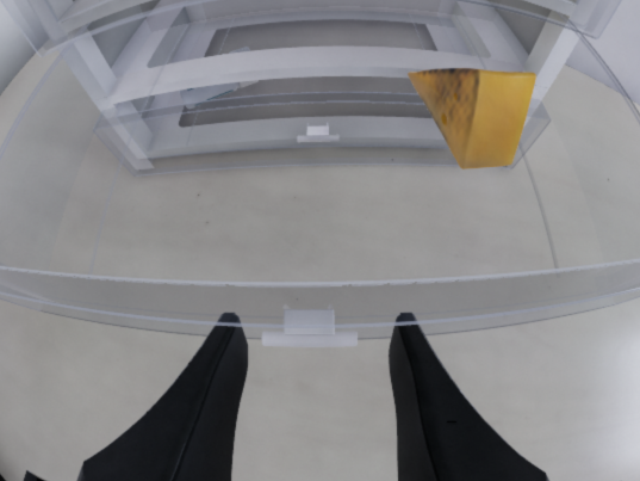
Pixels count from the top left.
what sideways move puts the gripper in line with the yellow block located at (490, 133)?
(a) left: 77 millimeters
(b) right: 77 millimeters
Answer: b
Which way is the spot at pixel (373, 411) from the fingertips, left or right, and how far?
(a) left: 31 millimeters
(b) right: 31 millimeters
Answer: b
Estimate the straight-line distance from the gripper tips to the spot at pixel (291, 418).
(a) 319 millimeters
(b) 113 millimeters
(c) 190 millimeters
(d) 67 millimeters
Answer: b
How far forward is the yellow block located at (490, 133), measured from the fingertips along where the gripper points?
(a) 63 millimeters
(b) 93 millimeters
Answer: a
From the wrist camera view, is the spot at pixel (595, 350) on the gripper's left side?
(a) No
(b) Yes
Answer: a
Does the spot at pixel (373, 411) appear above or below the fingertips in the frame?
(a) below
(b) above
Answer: a
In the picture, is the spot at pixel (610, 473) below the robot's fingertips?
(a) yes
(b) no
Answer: a
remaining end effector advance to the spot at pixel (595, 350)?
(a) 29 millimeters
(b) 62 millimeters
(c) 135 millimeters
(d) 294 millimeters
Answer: a
